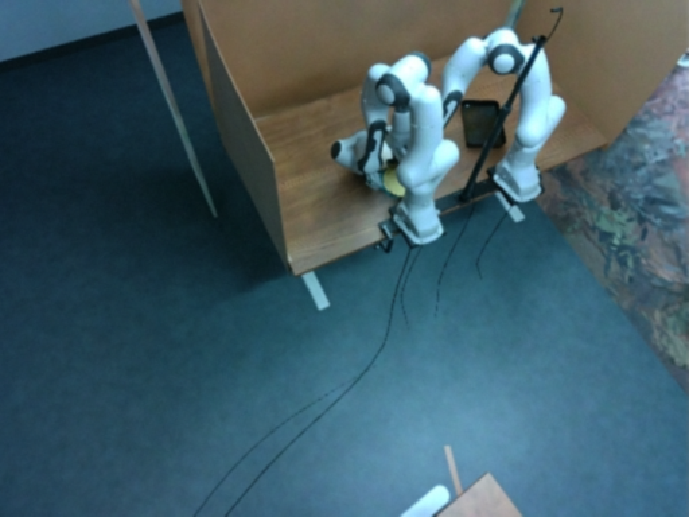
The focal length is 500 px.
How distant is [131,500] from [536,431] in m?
1.953

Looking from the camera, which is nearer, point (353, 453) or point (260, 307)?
point (353, 453)

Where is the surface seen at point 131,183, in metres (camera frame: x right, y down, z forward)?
(-1.293, -0.453, 3.026)

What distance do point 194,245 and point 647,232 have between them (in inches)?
93.05

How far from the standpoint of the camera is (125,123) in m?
3.227

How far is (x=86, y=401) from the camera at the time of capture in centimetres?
246.1

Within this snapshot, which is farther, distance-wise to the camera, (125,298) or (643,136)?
(125,298)

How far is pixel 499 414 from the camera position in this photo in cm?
251.3

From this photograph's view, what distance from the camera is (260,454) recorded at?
238.7 cm

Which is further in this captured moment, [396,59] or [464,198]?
[396,59]

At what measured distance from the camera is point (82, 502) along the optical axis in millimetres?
2268

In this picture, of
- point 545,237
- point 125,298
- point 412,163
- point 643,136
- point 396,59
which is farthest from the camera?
point 545,237

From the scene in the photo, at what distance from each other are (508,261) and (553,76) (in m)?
1.017

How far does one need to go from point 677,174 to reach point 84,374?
2.921m

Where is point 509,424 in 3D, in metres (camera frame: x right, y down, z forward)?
(0.823, 0.829, 2.491)

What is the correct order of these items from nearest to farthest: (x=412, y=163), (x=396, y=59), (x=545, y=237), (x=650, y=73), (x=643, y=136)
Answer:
1. (x=412, y=163)
2. (x=650, y=73)
3. (x=643, y=136)
4. (x=396, y=59)
5. (x=545, y=237)

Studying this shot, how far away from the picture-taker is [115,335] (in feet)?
8.568

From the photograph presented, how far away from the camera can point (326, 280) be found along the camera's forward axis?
279.6cm

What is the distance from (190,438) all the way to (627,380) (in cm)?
224.7

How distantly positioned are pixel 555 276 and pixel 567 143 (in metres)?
0.835

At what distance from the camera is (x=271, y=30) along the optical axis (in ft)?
6.589

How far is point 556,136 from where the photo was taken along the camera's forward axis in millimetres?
2374

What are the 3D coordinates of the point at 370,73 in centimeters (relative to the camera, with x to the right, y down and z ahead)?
(8.7, -61.2, 165.0)
